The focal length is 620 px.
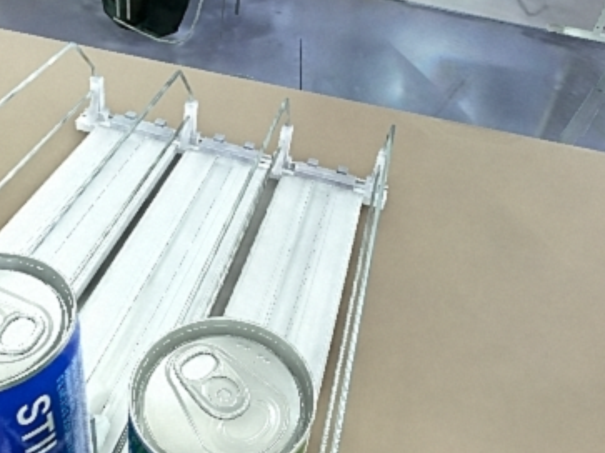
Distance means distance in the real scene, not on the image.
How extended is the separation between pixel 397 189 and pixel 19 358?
37.4 cm

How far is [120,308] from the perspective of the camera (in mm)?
352

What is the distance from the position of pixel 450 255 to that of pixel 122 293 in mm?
232

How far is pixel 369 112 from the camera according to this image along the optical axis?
58.9 centimetres

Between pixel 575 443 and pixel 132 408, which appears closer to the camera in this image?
pixel 132 408

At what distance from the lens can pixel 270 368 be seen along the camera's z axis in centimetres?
18.3

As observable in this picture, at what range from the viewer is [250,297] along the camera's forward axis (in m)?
0.376

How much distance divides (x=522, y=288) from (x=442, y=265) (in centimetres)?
5.8

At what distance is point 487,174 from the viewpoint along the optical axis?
21.38 inches

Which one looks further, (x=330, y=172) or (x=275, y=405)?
(x=330, y=172)

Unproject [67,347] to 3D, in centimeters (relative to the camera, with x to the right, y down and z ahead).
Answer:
(-6.7, 3.4, 17.7)

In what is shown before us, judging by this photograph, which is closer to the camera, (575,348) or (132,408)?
(132,408)

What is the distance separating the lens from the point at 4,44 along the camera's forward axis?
1.867ft

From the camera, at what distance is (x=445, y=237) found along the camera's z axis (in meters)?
0.467

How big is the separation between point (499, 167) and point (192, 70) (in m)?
0.299

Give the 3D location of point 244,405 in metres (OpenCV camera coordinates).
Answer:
(-0.016, 0.049, 0.171)

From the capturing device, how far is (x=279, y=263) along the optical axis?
401 millimetres
